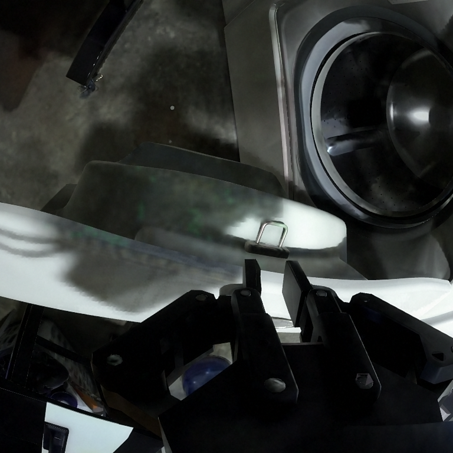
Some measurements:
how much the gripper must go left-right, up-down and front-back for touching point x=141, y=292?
0.090 m to the left; 0.036 m down; 0.040 m forward.

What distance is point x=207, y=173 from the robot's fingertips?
0.385 m.

